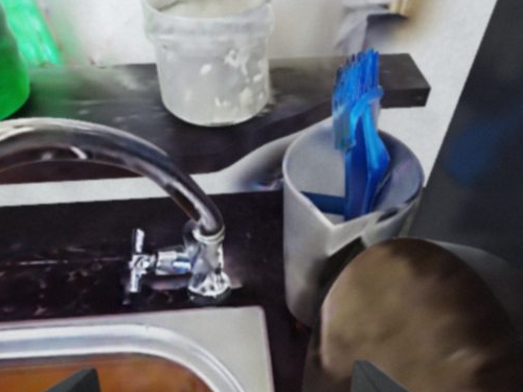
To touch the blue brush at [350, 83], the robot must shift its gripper 5.4 centimetres to the right, 4.8 centimetres up and 16.6 centimetres forward.
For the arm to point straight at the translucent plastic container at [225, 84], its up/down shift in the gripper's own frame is 4.1 centimetres up.
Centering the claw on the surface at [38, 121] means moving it 9.5 centimetres to the left and 3.3 centimetres up.
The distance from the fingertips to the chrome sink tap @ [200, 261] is 27.5 centimetres.
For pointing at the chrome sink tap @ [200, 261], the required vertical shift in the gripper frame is down.
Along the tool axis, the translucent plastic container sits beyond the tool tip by 24.3 centimetres.
